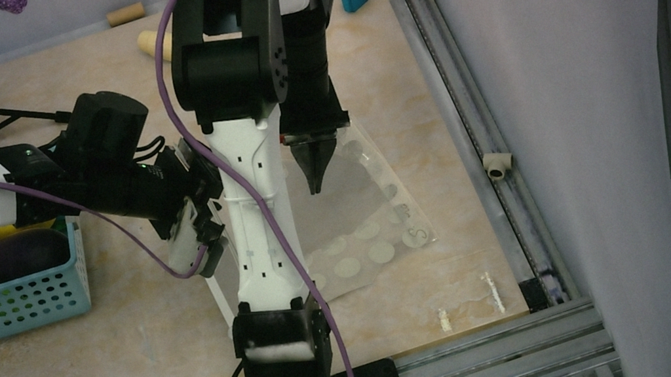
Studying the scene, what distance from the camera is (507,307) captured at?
64.95 inches

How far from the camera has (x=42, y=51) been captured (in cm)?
214.7

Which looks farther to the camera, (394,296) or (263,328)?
(394,296)

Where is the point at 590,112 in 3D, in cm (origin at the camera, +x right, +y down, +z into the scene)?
(20.8, -6.2, 129.1)

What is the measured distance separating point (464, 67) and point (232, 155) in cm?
63.2

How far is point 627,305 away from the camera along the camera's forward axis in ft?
4.679

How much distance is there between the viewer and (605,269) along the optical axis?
1482 mm

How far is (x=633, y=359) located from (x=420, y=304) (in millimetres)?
268

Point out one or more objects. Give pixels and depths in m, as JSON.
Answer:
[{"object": "light blue plastic basket", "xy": [80, 300], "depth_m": 1.760}, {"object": "black microphone stand", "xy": [64, 116], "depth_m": 2.012}, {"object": "small beige pipe fitting", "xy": [495, 164], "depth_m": 1.837}]

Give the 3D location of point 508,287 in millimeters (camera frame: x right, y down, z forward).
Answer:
(183, 104, 1670)

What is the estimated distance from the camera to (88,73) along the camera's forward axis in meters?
2.090

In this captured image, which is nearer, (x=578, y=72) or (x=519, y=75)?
(x=578, y=72)

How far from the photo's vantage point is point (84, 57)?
2117 mm

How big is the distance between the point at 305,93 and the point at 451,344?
1.041ft

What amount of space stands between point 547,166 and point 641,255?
14.16 inches

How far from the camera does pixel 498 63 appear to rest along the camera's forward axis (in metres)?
1.731

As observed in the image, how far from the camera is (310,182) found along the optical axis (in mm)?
1777

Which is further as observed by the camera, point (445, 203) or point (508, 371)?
point (445, 203)
